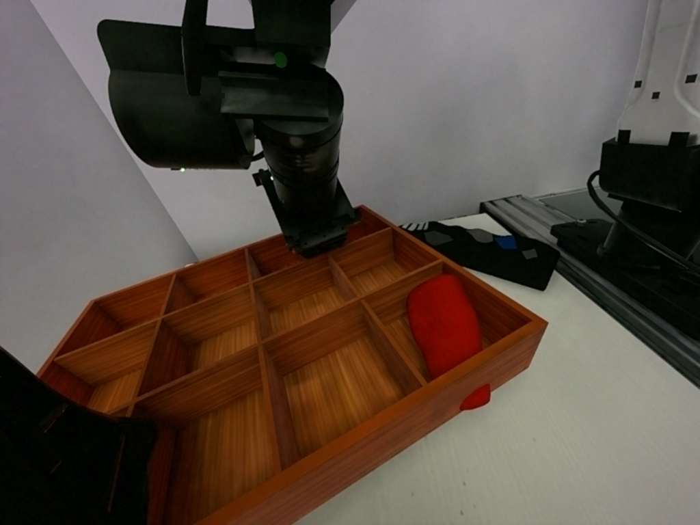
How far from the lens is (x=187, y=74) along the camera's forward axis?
115mm

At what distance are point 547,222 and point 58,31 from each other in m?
0.887

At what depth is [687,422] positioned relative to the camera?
177 mm

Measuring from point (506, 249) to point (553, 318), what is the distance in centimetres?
13.0

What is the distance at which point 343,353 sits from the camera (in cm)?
21.3

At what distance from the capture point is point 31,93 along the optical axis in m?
0.364

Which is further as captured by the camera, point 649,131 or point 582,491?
point 649,131

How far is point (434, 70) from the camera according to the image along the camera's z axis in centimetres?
42.3

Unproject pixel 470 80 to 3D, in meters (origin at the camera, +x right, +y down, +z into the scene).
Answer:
(0.217, -0.327, 0.431)

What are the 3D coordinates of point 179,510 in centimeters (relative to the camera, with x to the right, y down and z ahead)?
(-10.3, 14.9, 14.5)

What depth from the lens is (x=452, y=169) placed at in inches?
20.27

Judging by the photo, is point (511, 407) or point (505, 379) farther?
point (511, 407)

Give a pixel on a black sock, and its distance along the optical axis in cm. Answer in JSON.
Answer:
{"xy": [507, 257], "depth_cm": 35.7}

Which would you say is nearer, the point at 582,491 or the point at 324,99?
the point at 324,99

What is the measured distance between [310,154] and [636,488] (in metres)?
0.301

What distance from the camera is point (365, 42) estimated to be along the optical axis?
1.323ft

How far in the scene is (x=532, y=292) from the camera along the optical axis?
1.004 ft

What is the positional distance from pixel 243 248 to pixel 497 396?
1.038ft
